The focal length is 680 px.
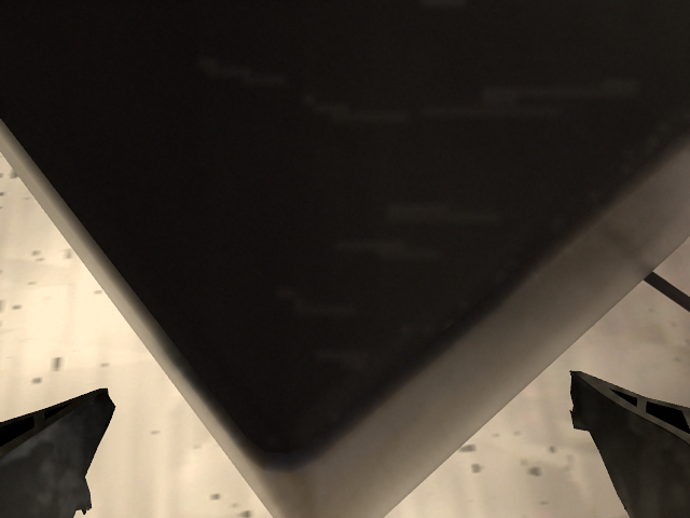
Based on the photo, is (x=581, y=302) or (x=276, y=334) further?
(x=581, y=302)

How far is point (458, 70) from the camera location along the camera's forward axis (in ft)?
0.333

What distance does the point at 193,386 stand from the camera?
82 mm

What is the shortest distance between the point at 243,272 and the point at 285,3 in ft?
0.160

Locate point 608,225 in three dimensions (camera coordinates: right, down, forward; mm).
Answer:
(39, -5, 101)

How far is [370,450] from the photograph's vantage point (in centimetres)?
9.8

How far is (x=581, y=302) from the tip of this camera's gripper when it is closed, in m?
0.062

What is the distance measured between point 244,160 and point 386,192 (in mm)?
20

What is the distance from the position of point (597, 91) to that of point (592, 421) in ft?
0.172

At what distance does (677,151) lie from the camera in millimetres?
99

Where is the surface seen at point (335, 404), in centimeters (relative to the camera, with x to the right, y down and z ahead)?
(-0.1, 1.7, 7.8)

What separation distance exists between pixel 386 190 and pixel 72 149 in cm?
4.4

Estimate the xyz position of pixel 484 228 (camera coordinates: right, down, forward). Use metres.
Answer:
(0.018, -0.004, 0.088)

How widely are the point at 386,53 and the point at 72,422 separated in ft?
0.244

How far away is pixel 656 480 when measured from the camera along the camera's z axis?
9.0 cm

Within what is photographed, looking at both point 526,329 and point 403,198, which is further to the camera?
point 526,329

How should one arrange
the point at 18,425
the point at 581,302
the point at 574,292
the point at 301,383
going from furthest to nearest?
the point at 581,302 > the point at 574,292 > the point at 18,425 > the point at 301,383

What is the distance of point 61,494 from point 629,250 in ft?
0.379

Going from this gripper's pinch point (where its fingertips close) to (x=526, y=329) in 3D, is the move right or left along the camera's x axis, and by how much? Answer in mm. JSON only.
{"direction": "right", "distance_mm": 33}

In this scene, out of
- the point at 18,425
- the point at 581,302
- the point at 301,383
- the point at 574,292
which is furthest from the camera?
the point at 581,302

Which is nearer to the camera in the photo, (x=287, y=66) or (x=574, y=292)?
(x=287, y=66)

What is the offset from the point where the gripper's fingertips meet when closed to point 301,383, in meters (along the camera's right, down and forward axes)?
(-0.005, -0.015, -0.046)

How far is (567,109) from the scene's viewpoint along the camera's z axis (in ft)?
0.321

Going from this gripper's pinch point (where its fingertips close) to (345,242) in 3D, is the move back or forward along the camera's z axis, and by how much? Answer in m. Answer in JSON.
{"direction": "back", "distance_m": 0.037}

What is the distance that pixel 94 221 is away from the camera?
0.090 metres

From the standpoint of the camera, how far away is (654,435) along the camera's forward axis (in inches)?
3.52

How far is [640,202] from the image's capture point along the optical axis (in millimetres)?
107
